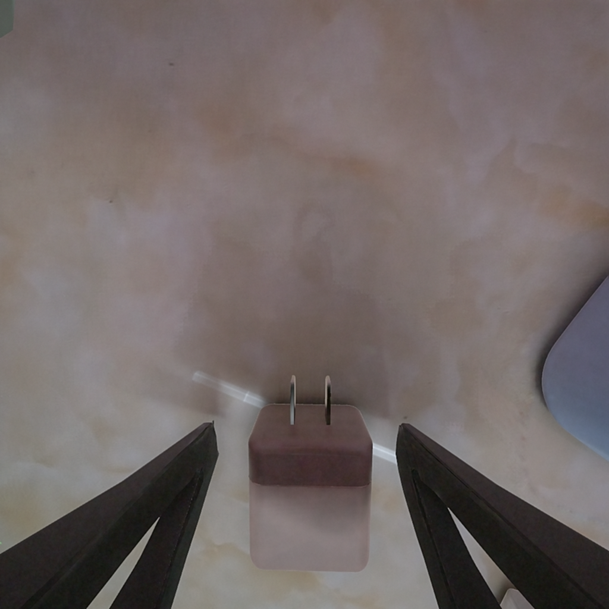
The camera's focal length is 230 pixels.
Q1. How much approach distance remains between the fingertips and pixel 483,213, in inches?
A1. 1.1 inches or so.

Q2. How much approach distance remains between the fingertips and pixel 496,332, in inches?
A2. 0.7 inches or so.

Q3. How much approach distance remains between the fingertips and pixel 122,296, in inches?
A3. 0.9 inches or so.

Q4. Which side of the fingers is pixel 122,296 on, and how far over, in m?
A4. Around 0.076 metres to the left.

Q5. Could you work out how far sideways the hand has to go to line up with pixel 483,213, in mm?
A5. It comes to 69 millimetres to the right.

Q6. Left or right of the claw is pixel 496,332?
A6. For pixel 496,332, it's right.

